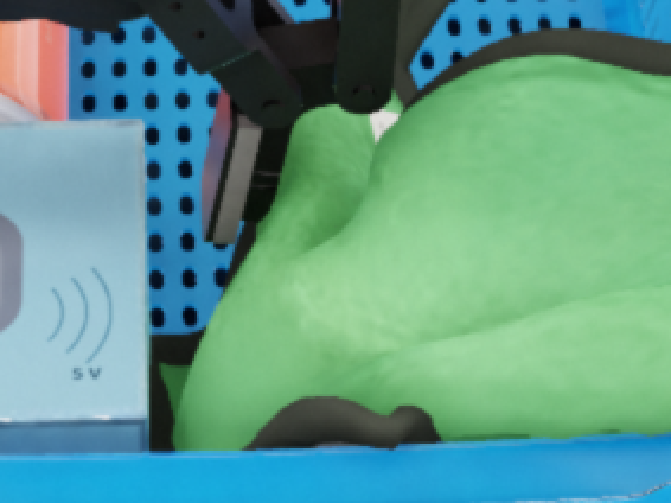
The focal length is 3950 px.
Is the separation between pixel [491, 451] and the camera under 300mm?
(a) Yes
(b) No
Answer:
(b) No
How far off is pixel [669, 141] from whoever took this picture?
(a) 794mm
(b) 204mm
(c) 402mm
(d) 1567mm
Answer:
(a) 794mm
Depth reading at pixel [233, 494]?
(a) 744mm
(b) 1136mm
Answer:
(a) 744mm
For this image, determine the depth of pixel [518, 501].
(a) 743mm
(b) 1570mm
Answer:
(a) 743mm
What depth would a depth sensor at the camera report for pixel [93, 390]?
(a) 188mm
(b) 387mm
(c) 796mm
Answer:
(c) 796mm
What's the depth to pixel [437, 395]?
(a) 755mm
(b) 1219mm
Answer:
(a) 755mm
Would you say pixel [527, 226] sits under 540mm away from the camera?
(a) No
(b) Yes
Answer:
(a) No
